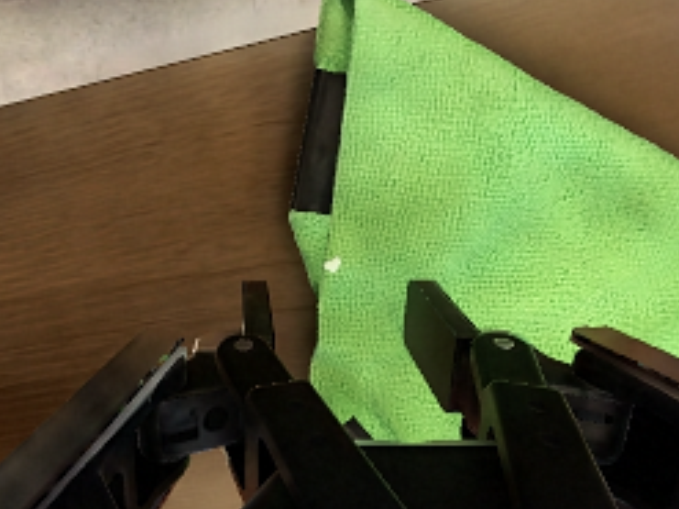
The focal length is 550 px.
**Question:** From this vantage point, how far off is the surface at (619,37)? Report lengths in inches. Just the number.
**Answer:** 8.1

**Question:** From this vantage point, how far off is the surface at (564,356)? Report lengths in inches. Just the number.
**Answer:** 9.3

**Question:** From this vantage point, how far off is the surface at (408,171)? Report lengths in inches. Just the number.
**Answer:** 7.5

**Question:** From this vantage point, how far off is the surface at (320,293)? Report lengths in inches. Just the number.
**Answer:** 8.1

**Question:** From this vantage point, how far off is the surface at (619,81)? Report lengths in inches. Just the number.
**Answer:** 8.3

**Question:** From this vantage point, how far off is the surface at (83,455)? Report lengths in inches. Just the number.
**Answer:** 3.2

